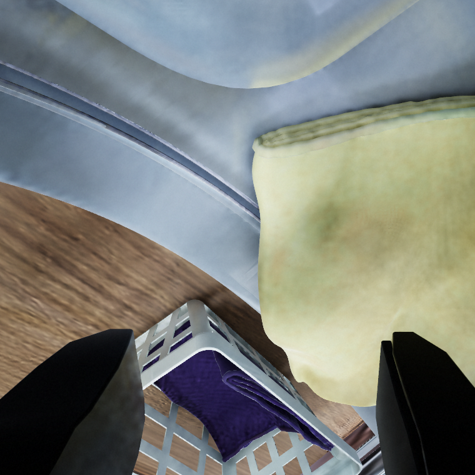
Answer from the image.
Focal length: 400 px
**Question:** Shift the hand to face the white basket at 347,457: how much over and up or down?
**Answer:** 4 cm right, 18 cm down

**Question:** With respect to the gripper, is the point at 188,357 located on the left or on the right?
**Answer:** Left

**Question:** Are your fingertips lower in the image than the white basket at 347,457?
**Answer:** No

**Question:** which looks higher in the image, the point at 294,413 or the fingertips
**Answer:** The fingertips

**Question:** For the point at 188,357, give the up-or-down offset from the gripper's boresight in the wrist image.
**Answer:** 7 cm down

